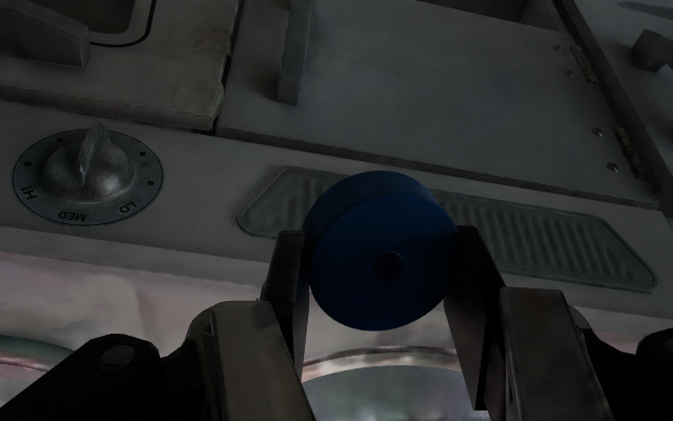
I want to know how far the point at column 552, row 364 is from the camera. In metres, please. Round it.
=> about 0.08 metres
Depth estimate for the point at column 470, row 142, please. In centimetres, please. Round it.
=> about 33 centimetres
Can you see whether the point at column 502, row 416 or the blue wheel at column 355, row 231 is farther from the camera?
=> the blue wheel at column 355, row 231
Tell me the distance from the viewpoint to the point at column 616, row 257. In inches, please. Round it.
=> about 12 inches
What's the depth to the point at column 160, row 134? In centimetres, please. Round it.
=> about 29 centimetres
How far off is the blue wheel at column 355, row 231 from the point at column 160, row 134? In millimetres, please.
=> about 183 millimetres
